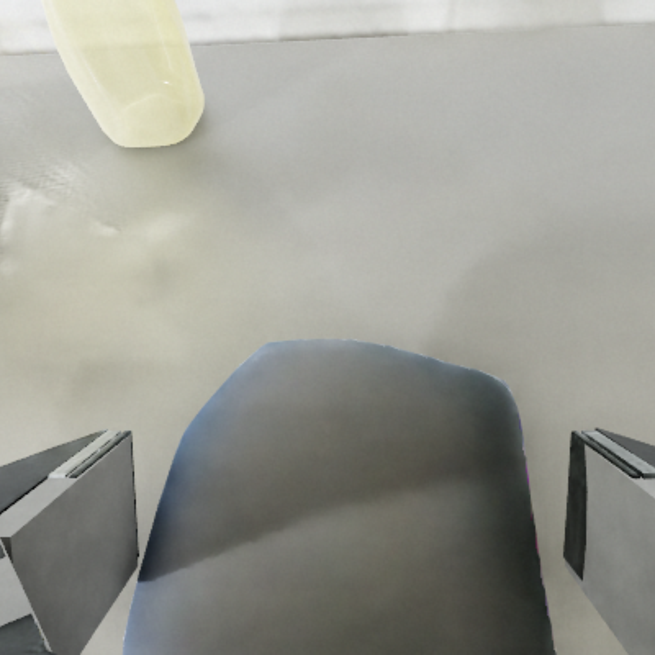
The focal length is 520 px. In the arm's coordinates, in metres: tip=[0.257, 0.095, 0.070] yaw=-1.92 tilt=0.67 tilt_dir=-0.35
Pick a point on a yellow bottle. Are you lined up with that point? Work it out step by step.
Yellow bottle: at (105, 49)
Where the gripper would land if lowered straight down: (348, 511)
Error right in the image ~ -0.087 m
Error up in the image ~ 0.149 m
Image right, in the arm's axes = (cos(yaw), sin(yaw)) = (cos(-1.92), sin(-1.92)) = (-0.342, -0.940)
Image up, in the arm's axes = (-sin(yaw), cos(yaw)) = (0.940, -0.342)
Move = error right * image right + error up * image up = -0.087 * (-0.342, -0.940) + 0.149 * (0.940, -0.342) = (0.170, 0.031) m
New position = tip + move = (0.257, 0.095) + (0.170, 0.031) = (0.427, 0.126) m
Distance to move = sqrt(0.170**2 + 0.031**2) = 0.173 m
Lined up (within 0.02 m)? 0.173 >= 0.02, so no
